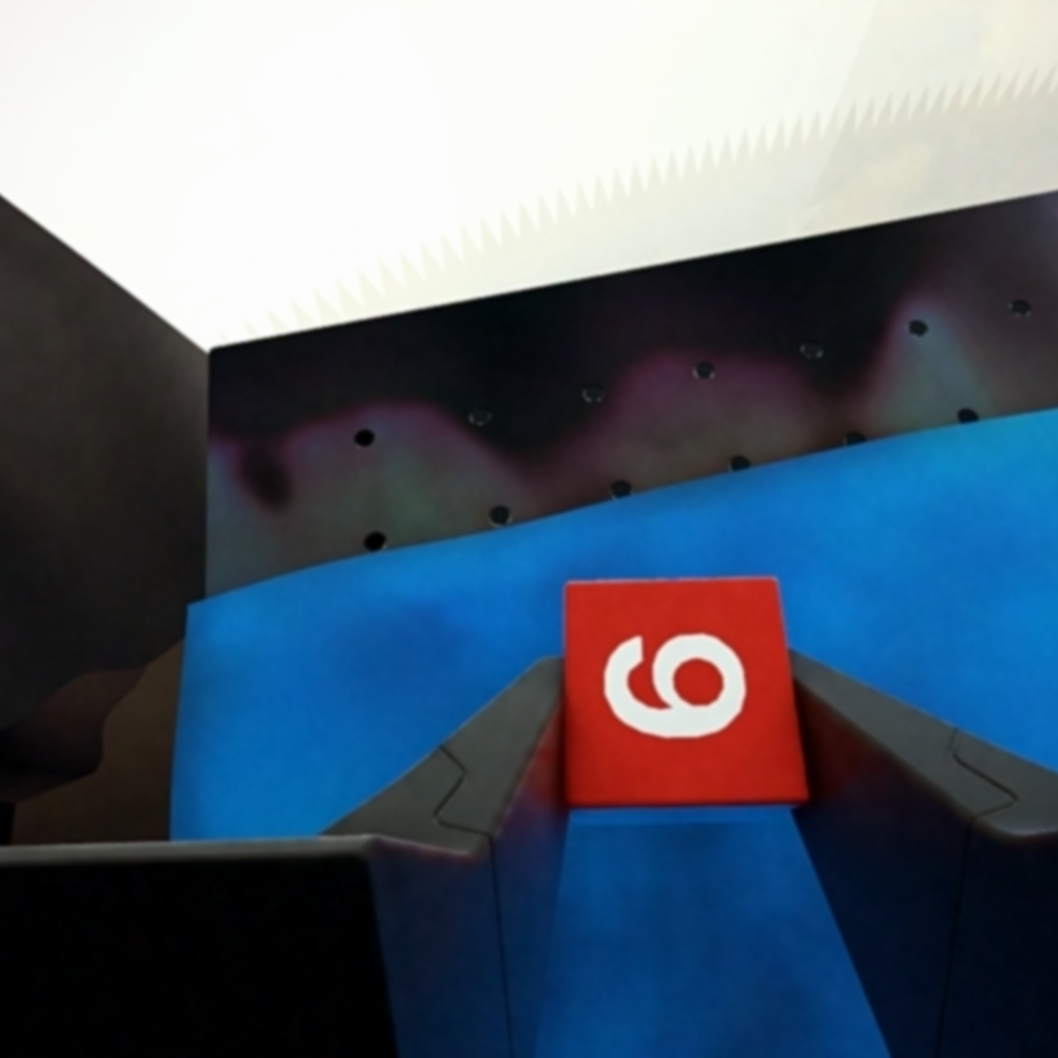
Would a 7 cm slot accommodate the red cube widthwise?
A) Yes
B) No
A
